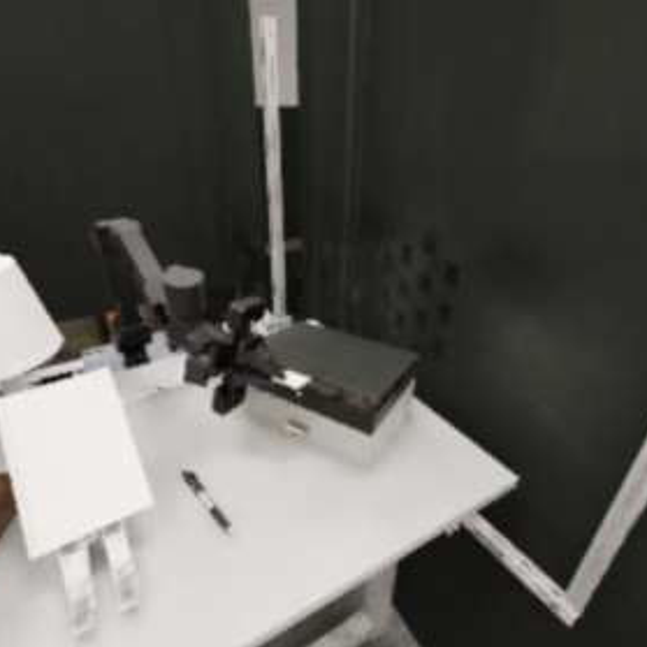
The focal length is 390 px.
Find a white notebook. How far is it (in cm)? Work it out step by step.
Pixel: (86, 469)
Endpoints: (49, 385), (92, 533)
Apparent size = sqrt((92 - 49)^2 + (533 - 385)^2) = 154 px
True size ≈ 18.7 cm
Depth = focal length * true size / apparent size = 390 * 18.7 / 154 = 47.4 cm
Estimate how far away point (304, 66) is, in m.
1.242
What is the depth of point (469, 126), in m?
0.609
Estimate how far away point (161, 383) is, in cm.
81.0
